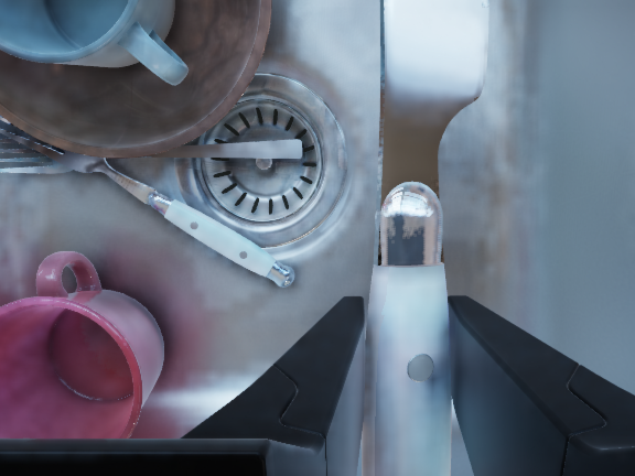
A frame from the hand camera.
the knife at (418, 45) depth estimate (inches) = 3.8
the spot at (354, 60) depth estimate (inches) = 13.6
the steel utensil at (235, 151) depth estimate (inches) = 14.4
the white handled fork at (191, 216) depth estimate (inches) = 13.7
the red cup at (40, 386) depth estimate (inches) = 14.0
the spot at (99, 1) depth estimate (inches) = 13.0
